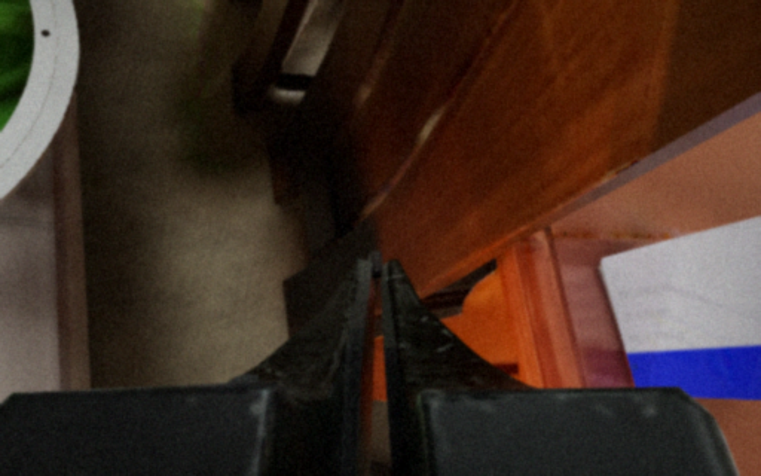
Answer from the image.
The side offset from the fingertips to the circular frame ring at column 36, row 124 works out to 23.2cm left.
Along the tool axis, the circular frame ring sits beyond the tool tip by 19.7cm.
